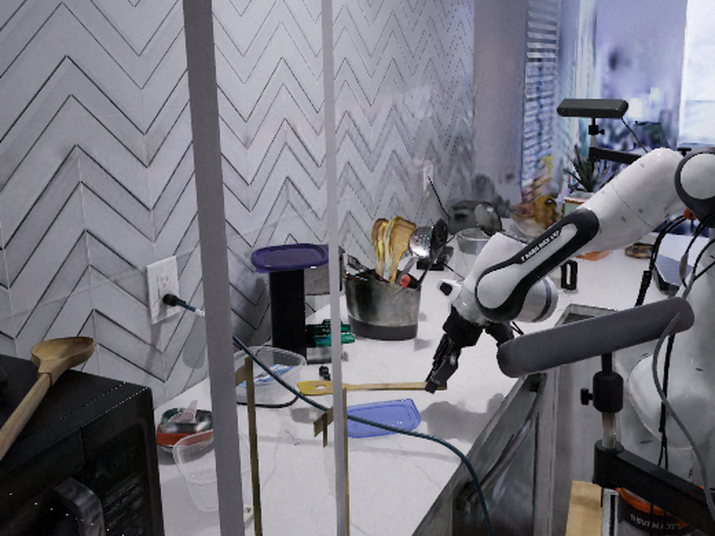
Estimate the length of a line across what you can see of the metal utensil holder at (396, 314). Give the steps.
Physical size ~ 18.8 cm
Opposite edges: (346, 304), (419, 308)
Size in the image = sqrt((419 - 346)**2 + (308 - 304)**2) = 73 px
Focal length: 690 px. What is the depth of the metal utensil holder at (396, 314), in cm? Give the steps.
Depth = focal length * physical size / size in the image = 690 * 18.8 / 73 = 177.7 cm
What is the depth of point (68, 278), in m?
1.175
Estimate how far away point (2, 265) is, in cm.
106.5
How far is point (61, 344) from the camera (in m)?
0.883
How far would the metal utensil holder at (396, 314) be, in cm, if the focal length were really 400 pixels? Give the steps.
Depth = focal length * physical size / size in the image = 400 * 18.8 / 73 = 103.0 cm
